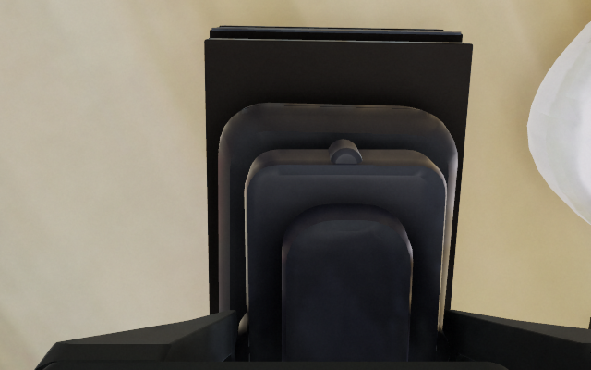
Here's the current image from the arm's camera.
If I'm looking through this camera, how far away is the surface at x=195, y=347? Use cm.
11.2 centimeters.

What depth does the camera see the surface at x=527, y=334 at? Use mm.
Approximately 113 millimeters.

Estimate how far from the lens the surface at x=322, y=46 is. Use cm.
Close to 20.5 centimeters.

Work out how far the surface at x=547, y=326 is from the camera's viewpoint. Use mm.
I'd say 120 millimeters.

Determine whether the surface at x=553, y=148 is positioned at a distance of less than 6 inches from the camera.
No.

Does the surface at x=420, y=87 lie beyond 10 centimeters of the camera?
Yes.

